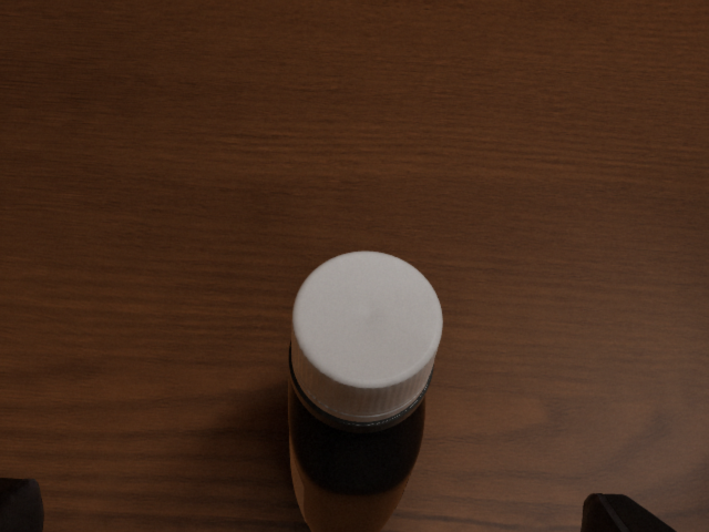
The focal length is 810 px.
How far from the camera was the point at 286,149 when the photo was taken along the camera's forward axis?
12.18 inches

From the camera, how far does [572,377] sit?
10.67 inches

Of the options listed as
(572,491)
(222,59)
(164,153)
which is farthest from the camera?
(222,59)

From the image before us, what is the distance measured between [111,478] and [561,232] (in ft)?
0.57

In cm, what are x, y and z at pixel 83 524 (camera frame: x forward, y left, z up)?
(24.1, 8.0, -7.7)

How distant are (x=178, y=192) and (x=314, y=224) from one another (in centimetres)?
5.1

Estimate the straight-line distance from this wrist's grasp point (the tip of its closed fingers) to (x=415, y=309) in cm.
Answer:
6.4

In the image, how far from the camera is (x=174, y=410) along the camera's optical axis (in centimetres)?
25.9

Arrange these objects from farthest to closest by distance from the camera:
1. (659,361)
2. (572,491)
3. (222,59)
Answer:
1. (222,59)
2. (659,361)
3. (572,491)

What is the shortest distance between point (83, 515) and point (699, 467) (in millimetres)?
191

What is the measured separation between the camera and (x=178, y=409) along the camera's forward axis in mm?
259

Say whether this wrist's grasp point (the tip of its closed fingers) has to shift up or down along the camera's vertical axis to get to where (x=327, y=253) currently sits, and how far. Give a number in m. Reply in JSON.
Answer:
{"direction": "up", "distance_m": 0.036}

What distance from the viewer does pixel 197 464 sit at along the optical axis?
251mm

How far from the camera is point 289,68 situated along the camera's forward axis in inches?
12.92

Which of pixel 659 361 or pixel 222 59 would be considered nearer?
pixel 659 361

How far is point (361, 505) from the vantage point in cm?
18.8

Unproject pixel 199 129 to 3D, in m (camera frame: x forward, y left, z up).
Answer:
(0.312, 0.059, 0.052)

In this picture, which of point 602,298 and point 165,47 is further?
point 165,47

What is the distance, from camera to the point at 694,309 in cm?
28.5

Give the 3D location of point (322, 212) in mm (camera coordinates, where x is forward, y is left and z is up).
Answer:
(297, 12, 20)

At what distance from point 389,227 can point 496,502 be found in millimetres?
102

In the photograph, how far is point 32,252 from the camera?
0.28 metres

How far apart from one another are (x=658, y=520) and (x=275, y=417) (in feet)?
0.59

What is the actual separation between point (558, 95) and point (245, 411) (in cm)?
17.8

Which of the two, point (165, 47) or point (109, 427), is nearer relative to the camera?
point (109, 427)

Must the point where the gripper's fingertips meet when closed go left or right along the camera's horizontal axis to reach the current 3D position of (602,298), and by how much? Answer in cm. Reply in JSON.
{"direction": "right", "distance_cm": 9.2}

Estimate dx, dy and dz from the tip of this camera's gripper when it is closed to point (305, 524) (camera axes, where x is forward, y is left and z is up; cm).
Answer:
(14.6, 1.0, -4.6)
